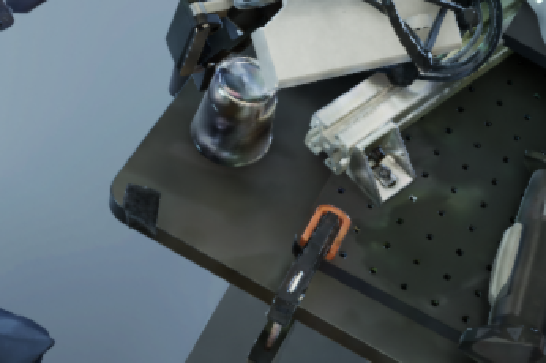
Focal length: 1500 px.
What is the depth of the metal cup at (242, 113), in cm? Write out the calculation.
Physical span ~ 5.9 cm
Edges: (203, 95), (272, 127)
Apparent span = sqrt((272 - 203)**2 + (127 - 95)**2) = 76 px
Distance from the camera = focal length * physical span / apparent span = 1500 * 5.9 / 76 = 116.4 cm
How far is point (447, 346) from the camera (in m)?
1.098
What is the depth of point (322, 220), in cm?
110.9
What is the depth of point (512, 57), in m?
1.266
